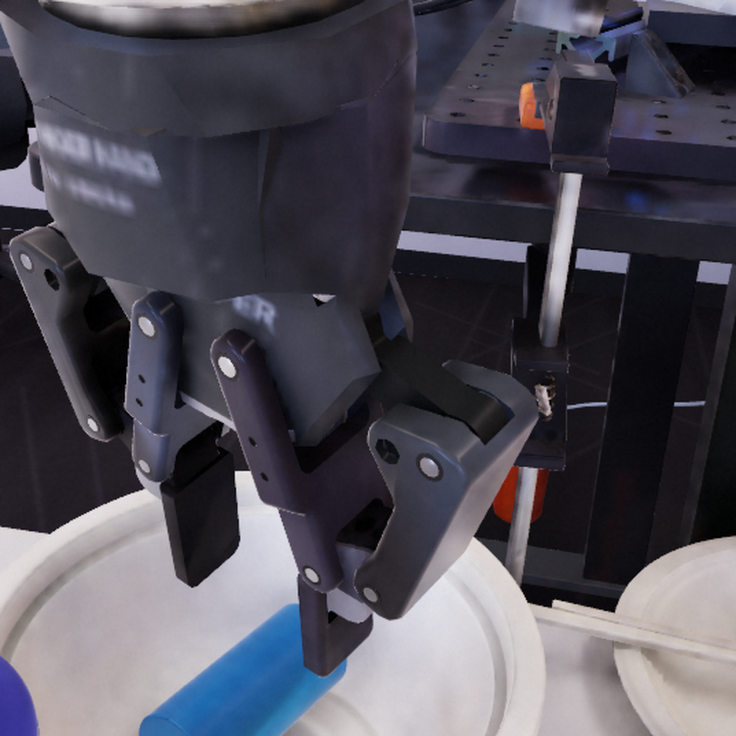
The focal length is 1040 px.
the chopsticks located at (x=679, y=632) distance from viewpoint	13 inches
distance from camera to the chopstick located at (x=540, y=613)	14 inches
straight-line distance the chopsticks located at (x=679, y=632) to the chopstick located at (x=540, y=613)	2 inches
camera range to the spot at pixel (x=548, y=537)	66 inches
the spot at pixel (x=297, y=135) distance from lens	7 inches
